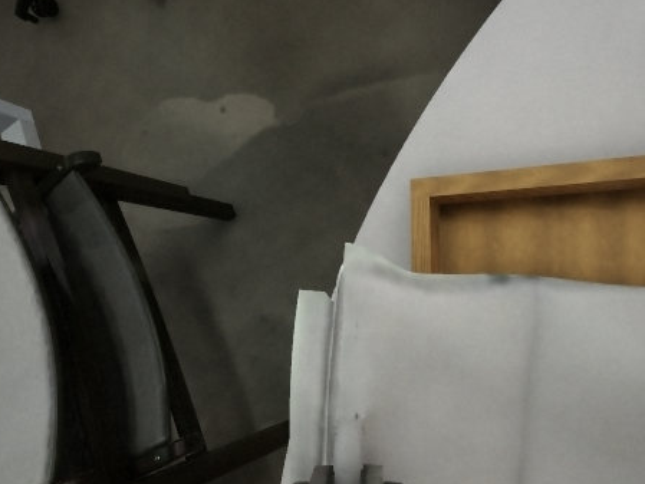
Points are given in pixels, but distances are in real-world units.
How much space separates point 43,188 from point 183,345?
527 mm

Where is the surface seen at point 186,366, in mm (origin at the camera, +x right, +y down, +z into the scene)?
(-309, 287, 1202)

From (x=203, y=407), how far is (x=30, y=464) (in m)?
0.649

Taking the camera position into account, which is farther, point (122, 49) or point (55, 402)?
point (122, 49)

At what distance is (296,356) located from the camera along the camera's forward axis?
16.4cm

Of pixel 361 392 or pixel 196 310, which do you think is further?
pixel 196 310

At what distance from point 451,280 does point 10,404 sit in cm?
60.1

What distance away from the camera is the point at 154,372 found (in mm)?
718

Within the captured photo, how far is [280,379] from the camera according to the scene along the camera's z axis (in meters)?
1.094

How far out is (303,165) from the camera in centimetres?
113.1

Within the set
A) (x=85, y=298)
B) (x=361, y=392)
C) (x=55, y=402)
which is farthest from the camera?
(x=85, y=298)

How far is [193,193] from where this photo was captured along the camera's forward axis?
4.104ft

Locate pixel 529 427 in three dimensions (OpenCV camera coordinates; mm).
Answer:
(80, 72, 194)

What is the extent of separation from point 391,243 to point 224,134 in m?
1.050

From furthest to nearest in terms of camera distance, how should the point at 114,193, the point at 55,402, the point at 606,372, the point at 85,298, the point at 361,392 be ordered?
the point at 114,193 > the point at 85,298 > the point at 55,402 > the point at 606,372 > the point at 361,392

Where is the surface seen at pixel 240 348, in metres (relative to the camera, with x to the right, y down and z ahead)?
(-0.177, 0.234, 1.145)

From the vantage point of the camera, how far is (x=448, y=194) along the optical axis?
20.8 centimetres

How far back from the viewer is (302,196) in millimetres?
1124

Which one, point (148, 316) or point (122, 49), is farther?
point (122, 49)

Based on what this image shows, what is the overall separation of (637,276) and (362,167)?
2.944 feet

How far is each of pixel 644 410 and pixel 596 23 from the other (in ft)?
0.510

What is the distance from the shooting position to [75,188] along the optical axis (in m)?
0.782

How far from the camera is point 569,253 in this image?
7.91 inches
